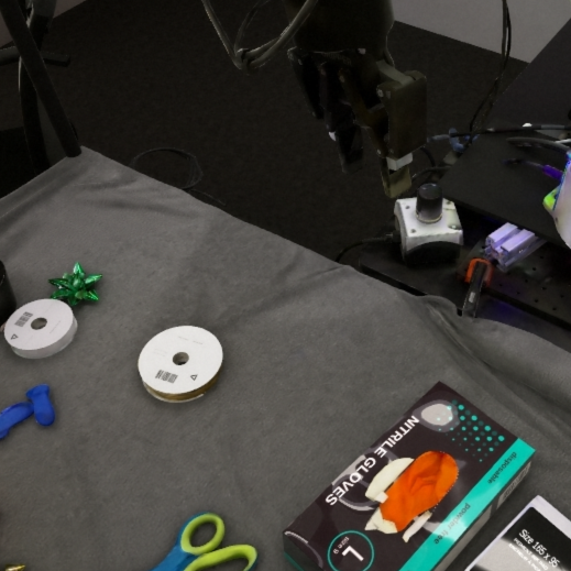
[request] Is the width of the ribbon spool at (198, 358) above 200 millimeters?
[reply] No
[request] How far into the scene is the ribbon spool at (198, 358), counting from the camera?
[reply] Roughly 906 millimeters
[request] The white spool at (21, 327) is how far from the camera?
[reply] Roughly 938 millimeters
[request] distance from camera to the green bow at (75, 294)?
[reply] Roughly 992 millimeters
